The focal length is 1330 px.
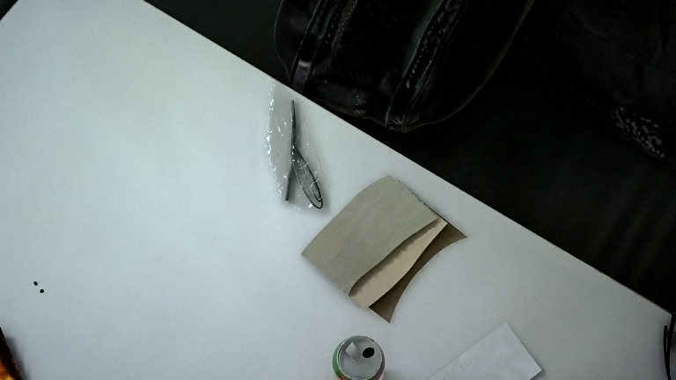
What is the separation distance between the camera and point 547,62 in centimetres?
211.7

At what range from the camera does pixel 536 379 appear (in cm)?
173.9

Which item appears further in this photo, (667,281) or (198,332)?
(667,281)

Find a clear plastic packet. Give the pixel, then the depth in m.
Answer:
(302, 171), 1.827 m

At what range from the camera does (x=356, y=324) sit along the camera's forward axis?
1758mm

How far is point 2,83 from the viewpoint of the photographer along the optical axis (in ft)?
6.139

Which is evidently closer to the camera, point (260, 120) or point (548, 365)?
point (548, 365)

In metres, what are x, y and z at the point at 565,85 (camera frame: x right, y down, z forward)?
(0.360, -0.165, 2.106)

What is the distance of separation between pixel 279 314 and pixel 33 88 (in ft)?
1.569

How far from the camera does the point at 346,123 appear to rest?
1.865 metres

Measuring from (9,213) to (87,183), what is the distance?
11.2 centimetres

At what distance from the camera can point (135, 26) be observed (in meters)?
1.911

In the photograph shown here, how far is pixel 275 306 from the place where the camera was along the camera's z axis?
176.4cm

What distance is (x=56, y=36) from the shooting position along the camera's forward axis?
74.85 inches

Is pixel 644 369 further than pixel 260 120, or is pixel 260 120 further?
pixel 260 120

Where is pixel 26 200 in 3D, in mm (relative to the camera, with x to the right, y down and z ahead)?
(-422, 14, 1808)

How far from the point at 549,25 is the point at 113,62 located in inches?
26.88

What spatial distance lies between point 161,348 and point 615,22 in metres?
0.830
